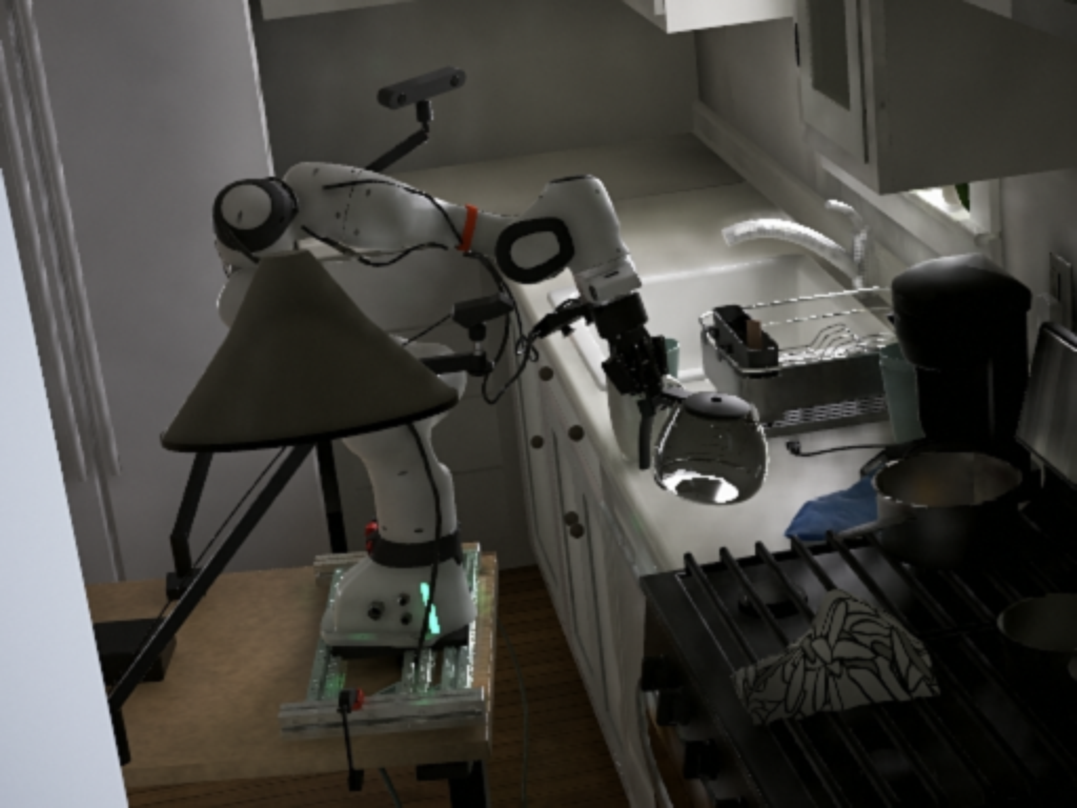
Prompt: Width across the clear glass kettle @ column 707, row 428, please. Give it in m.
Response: 0.16 m.

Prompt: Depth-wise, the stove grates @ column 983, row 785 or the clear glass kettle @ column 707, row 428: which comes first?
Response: The stove grates.

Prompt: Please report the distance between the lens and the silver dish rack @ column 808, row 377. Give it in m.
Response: 3.17 m.

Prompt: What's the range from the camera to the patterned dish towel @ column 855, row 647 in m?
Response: 2.29 m.

